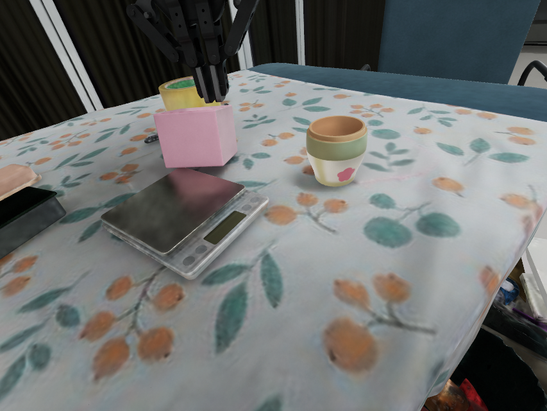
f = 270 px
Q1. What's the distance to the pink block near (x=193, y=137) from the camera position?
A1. I'd estimate 29.0 centimeters.

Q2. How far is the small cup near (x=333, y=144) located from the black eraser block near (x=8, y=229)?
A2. 30.0 centimeters

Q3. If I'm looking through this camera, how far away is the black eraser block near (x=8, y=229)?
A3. 24.0 centimeters from the camera.

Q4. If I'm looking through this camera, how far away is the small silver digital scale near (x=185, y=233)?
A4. It's roughly 21.7 centimeters from the lens.

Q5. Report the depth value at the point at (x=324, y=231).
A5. Maybe 22.6 centimeters.

